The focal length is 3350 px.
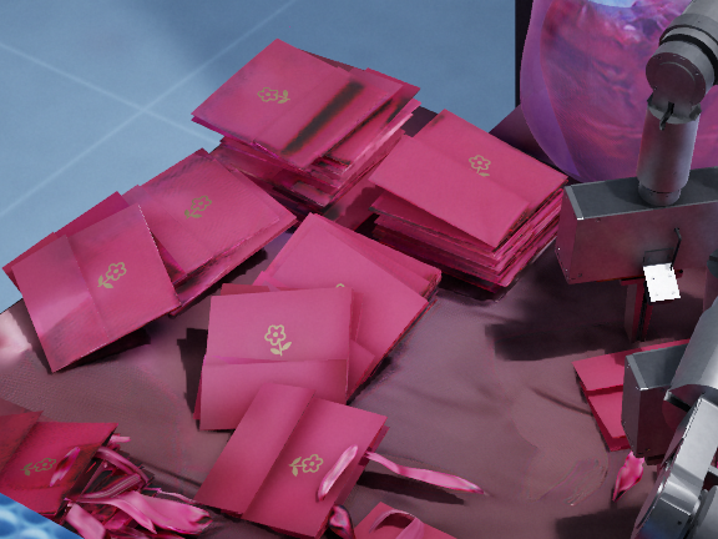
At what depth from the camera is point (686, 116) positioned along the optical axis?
2902 mm

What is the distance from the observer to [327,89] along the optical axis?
3267 millimetres

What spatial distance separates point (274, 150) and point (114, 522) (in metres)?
0.466

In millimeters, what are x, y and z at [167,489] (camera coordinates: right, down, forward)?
(-170, 195, 2974)

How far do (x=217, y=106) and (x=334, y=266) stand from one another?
0.255m

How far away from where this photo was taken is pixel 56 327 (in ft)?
10.245

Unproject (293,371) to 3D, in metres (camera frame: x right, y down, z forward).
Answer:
(-0.059, 0.092, 3.030)

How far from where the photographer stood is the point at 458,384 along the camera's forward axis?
3074 millimetres

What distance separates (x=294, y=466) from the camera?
2.963 m

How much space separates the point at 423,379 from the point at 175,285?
26.1 centimetres

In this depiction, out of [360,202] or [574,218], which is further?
[360,202]

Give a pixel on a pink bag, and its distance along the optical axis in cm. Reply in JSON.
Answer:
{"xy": [301, 436], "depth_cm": 298.4}

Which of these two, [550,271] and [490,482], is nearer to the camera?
[490,482]

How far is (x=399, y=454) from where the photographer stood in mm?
3001

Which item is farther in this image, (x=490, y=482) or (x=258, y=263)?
(x=258, y=263)

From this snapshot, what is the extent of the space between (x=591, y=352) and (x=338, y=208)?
30.5 cm

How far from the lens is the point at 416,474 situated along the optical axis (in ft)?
9.690

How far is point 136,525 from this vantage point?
2.937 meters
